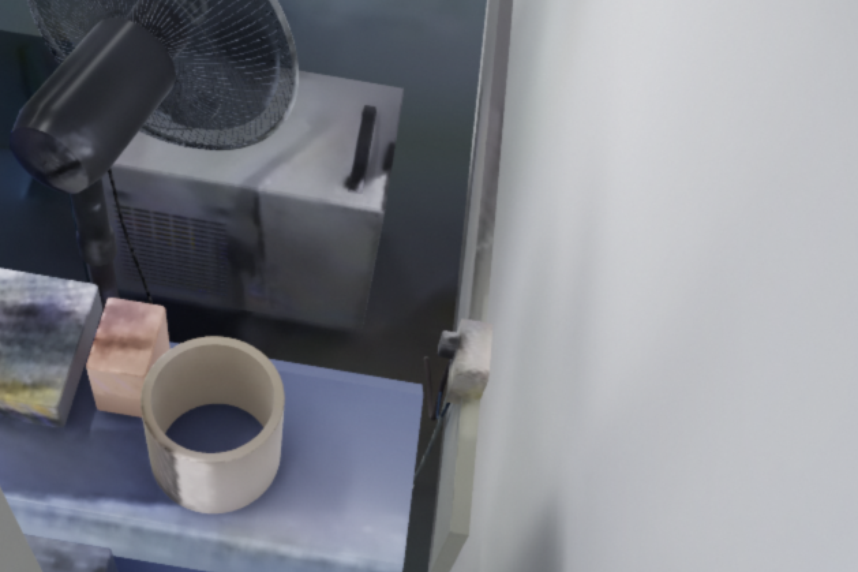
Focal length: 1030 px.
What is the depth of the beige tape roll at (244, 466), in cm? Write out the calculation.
Real span ≈ 11.2 cm
Opposite edges: (212, 336), (212, 513)
Apparent span = 513 - 336 = 177 px
Depth = focal length × real span / apparent span = 1030 × 11.2 / 177 = 65.2 cm
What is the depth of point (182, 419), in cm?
68.3
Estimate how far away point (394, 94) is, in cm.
182.5
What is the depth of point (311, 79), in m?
1.825
